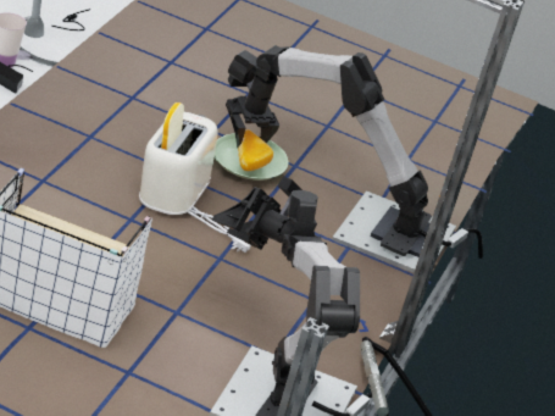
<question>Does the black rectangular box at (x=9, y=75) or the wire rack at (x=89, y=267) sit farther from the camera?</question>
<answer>The black rectangular box</answer>
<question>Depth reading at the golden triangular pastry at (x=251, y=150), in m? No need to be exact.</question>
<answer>4.1 m</answer>
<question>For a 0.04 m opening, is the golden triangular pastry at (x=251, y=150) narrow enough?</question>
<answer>No</answer>
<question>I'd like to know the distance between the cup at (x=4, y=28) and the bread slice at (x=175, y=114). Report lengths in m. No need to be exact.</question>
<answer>0.7 m</answer>
